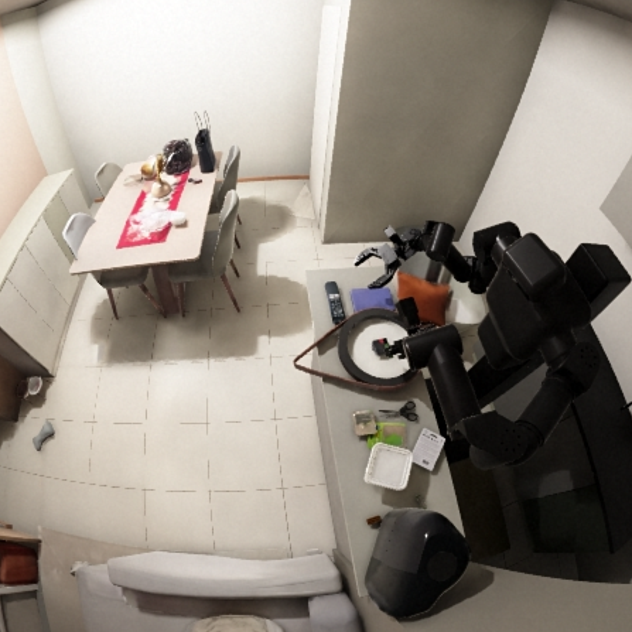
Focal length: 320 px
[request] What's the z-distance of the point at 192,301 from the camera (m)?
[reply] 2.42 metres
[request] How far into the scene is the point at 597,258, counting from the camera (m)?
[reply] 0.62 metres
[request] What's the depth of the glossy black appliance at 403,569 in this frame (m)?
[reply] 0.49 metres
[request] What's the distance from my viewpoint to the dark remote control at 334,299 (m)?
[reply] 1.18 metres
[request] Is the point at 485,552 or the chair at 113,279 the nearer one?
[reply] the point at 485,552
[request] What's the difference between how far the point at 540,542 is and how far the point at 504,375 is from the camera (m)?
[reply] 0.21 metres
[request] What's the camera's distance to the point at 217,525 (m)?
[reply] 1.54 metres
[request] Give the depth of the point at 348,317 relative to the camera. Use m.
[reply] 1.11 metres
